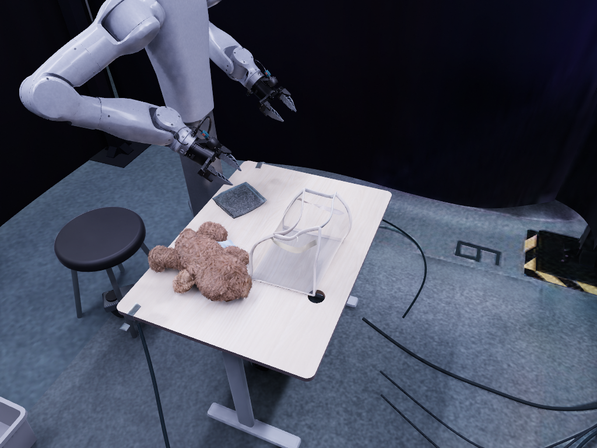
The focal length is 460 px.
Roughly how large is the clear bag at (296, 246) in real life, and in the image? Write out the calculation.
Physical span ~ 32.1 cm
Edges: (275, 286), (326, 193)
Apparent span = sqrt((326 - 275)**2 + (286 - 193)**2) = 106 px
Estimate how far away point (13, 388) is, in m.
1.782
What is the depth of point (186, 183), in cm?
171.7
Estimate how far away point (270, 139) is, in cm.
277.9
